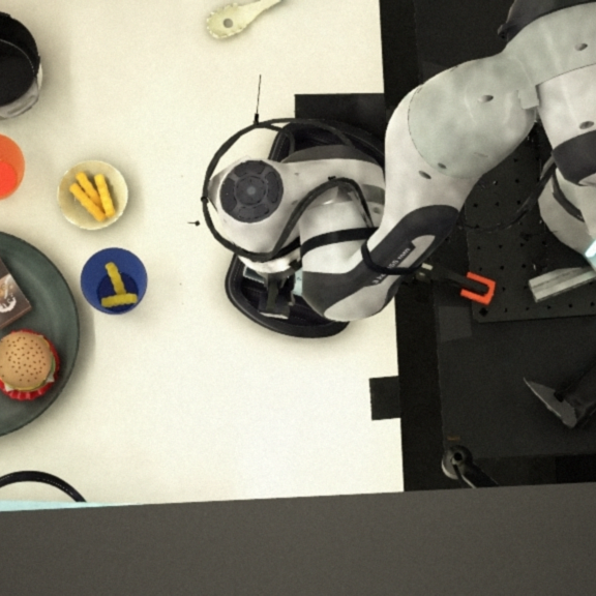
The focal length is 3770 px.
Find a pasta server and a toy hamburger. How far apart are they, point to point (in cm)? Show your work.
Pasta server: at (244, 11), depth ≈ 448.1 cm
Toy hamburger: at (27, 371), depth ≈ 433.7 cm
Gap across the image ≈ 49.1 cm
Depth gap = 448.1 - 433.7 = 14.4 cm
Distance = √(gap across the image² + depth gap²) = √(49.1² + 14.4²) = 51.2 cm
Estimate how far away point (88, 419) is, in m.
4.403
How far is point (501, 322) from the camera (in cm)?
440.2
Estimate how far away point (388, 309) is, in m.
4.429
